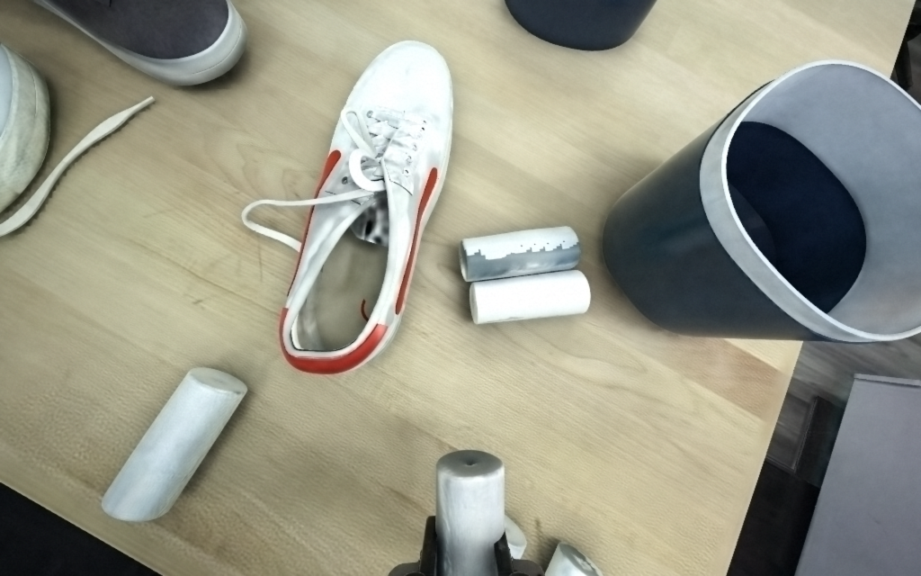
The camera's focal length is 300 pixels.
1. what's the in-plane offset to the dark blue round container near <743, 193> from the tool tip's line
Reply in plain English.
The lateral and vertical move bringing the gripper in line with the dark blue round container near <743, 193> is 22.8 cm right and 21.3 cm up.
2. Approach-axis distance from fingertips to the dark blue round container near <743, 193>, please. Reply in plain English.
The gripper's remaining advance to be level with the dark blue round container near <743, 193> is 6.6 cm.
